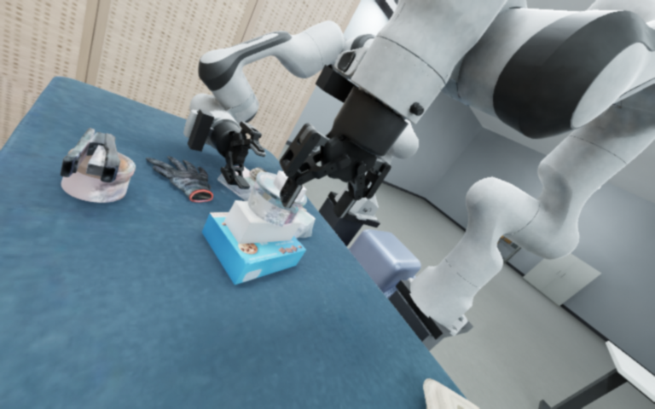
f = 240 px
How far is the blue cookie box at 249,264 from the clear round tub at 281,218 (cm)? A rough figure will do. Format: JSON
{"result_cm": 10}

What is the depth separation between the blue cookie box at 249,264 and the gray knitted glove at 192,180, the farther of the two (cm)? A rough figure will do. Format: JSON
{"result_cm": 17}

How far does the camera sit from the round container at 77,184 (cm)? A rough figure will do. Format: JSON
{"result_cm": 39}

